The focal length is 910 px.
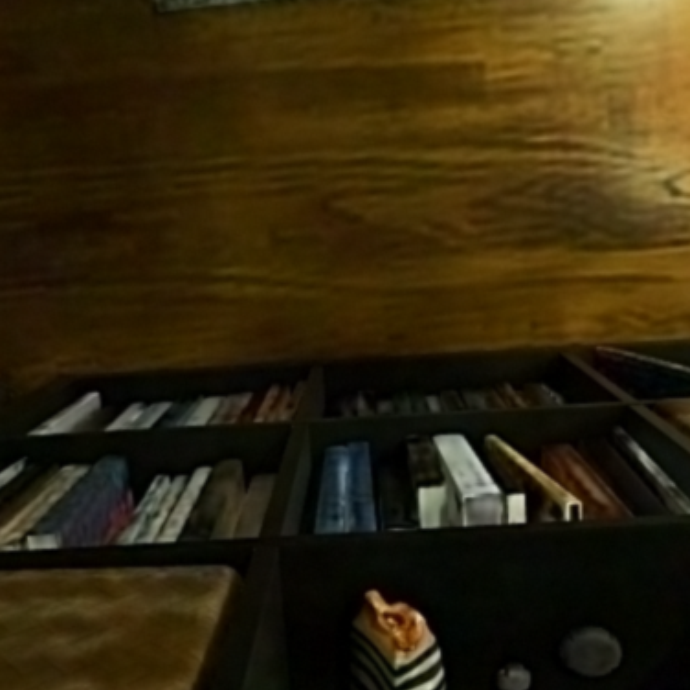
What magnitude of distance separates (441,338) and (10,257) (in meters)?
0.631

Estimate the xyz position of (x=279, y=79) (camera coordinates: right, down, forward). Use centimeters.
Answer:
(-8.8, -36.0, 128.5)

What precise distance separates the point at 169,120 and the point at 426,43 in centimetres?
36.7

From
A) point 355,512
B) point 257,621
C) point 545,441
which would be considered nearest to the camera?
point 257,621

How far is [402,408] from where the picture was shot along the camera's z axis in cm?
117.9

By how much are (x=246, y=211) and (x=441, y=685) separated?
85.8cm

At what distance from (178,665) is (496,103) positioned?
100.0 cm

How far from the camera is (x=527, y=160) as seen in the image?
4.242ft

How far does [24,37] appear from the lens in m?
1.285

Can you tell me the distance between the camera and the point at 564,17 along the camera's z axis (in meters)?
1.265

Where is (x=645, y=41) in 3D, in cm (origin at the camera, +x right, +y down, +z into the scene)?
(40.7, -40.9, 126.7)

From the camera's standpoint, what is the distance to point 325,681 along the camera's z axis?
622 millimetres

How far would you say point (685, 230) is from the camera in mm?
1302

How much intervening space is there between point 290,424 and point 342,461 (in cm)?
8.2

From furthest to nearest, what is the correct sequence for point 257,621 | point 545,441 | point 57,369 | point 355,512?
point 57,369 > point 545,441 > point 355,512 > point 257,621

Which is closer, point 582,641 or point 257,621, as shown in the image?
point 257,621

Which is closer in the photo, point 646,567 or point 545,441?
point 646,567

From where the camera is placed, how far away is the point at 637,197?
1.297 metres

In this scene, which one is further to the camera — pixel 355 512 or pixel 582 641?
pixel 355 512

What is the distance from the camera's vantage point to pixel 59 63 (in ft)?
4.227

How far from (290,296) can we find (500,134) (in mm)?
369

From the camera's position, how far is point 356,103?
4.223ft

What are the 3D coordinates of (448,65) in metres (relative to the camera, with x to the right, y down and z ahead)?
(0.142, -0.379, 1.277)
